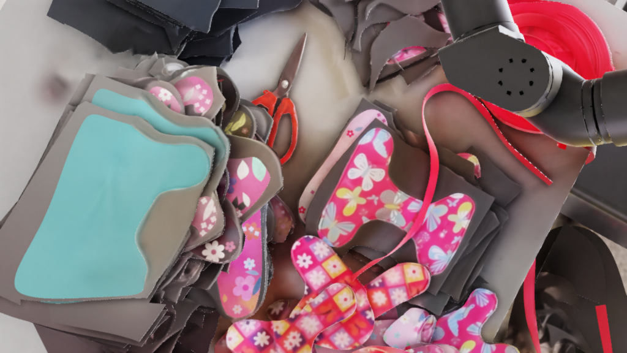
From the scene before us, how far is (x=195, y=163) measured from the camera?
1764 mm

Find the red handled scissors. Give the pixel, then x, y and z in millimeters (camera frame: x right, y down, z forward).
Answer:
(289, 68), at (-34, -156, 1945)

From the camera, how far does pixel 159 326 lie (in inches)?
71.26

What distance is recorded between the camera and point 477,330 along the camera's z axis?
6.223 ft

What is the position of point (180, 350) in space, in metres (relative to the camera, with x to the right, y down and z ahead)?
(-0.182, 0.238, 1.846)

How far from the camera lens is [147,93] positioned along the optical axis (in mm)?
1811

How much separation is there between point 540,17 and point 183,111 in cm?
53.5

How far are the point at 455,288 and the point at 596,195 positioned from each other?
497 mm

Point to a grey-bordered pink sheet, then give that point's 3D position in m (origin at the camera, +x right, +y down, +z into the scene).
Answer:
(361, 116), at (0.068, -0.085, 1.909)

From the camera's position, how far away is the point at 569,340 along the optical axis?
252.2 centimetres

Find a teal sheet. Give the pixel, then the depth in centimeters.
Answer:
(123, 190), 178.0 centimeters

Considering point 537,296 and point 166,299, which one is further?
point 537,296

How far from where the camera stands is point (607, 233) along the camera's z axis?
7.994ft

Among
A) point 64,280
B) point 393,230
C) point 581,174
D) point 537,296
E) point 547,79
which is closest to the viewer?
point 547,79

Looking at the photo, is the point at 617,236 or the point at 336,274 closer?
the point at 336,274

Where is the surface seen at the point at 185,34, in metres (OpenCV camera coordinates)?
(-0.180, -0.199, 1.896)

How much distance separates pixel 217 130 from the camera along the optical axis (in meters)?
1.78

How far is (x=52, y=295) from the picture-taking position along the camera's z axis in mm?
1768

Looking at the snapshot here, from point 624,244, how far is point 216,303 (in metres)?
0.94

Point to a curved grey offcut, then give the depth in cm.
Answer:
(409, 34), 194.8 cm

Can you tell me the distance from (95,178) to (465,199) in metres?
0.51
